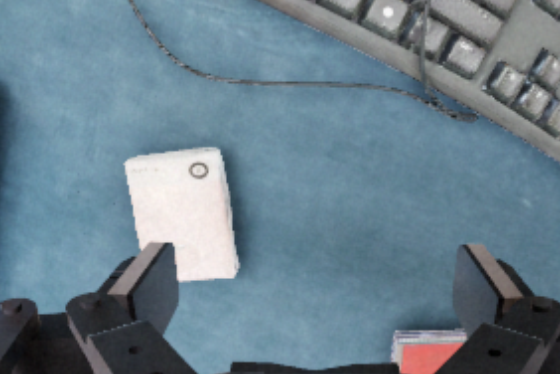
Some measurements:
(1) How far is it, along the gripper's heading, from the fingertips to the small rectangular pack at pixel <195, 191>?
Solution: 0.111 m.
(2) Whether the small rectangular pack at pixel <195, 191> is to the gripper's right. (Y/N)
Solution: N.
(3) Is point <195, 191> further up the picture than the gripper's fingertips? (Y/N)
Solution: Y.
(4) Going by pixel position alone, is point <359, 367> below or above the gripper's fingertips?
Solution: Below.
